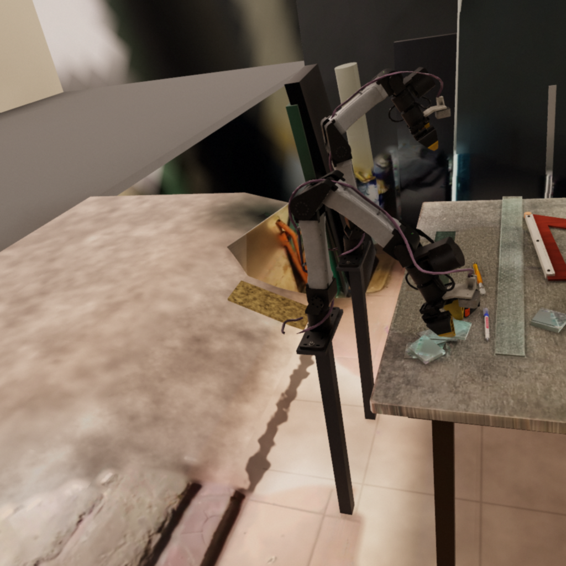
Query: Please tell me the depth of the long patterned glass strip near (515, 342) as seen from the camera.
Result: 4.3 feet
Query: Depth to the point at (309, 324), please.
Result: 4.8 feet
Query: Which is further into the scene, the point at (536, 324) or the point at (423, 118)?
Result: the point at (423, 118)
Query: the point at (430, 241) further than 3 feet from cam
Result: yep
